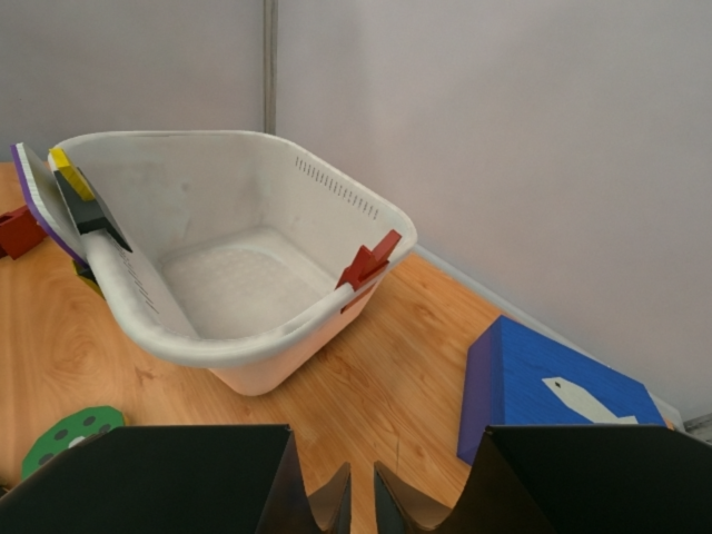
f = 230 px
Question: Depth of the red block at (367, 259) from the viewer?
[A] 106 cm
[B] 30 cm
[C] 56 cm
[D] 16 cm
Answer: D

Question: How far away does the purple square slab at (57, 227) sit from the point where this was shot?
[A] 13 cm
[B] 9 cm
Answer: A

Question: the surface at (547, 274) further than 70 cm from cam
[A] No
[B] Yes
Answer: A

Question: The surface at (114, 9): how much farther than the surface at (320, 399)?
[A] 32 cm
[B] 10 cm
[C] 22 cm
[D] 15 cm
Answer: C

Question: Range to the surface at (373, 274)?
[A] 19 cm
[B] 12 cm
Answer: A

